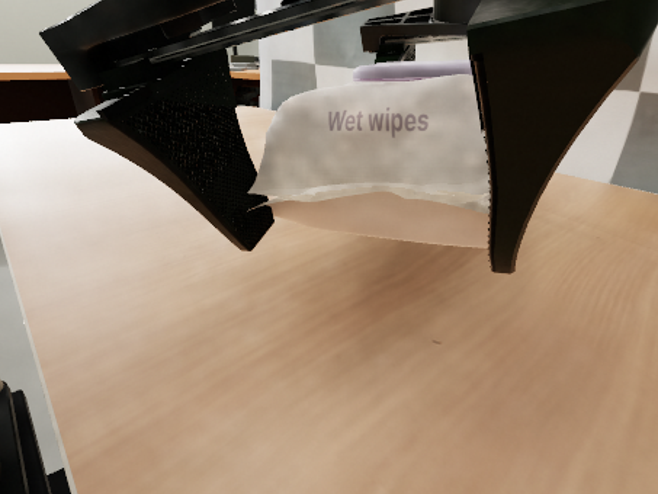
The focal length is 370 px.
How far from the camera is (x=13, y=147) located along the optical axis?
0.44 meters

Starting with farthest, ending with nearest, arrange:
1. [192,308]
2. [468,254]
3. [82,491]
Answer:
[468,254] > [192,308] > [82,491]

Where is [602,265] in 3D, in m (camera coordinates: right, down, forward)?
(0.163, 0.011, 0.214)

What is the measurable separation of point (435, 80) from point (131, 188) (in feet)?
0.93

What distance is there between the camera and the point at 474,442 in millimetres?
116

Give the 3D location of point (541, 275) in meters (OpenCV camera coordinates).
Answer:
(0.120, 0.016, 0.203)

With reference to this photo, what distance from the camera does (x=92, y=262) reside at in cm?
21.1

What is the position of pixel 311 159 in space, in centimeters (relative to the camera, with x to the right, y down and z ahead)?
(-0.7, -3.6, 14.9)

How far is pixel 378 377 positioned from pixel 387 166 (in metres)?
0.08

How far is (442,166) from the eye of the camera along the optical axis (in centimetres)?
12.4

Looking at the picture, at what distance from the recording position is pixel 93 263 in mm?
210

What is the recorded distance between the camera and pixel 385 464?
11.0 cm

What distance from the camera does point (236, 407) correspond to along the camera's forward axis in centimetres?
12.7

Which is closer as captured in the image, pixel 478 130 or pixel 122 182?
pixel 478 130

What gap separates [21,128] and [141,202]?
1.353ft

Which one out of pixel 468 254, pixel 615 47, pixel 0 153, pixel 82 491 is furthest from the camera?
pixel 0 153

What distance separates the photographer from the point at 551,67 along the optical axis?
2.08 inches

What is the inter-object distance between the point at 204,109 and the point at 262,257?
0.339ft

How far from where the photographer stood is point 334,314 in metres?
0.17

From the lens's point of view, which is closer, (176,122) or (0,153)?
(176,122)

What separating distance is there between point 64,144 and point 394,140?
1.587 ft

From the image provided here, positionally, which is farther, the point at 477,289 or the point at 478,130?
the point at 477,289

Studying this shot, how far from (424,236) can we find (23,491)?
15.2 centimetres
